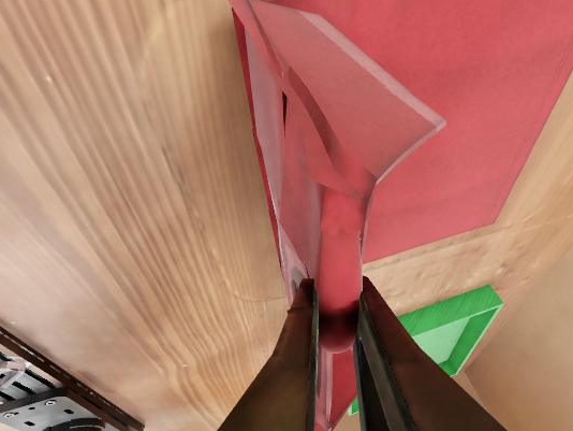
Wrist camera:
### how far between the point at column 490, row 16 and the point at column 470, row 185
Give it in cm.
17 cm

### Could you check if the point at column 322, row 54 is closer to the camera than 23 cm? True or false?
True

### Looking at this photo, what's the depth of the point at column 470, row 185, in cm?
36 cm

### Work out how much farther the point at column 332, row 412 lies from the camera than the point at column 278, row 382 does. Give it in cm.
25 cm

### I need to know if the point at column 490, row 16 is closer than 40 cm to the camera. True or false?
True

### Would the point at column 225, row 271 be more than 27 cm from the camera in this shot? True or false?
True

### camera to the point at column 325, row 353 distance pls
Give it in cm.
21 cm

### What's the length of the vector from the point at column 332, row 412 to the point at column 278, row 382, in cm?
29 cm

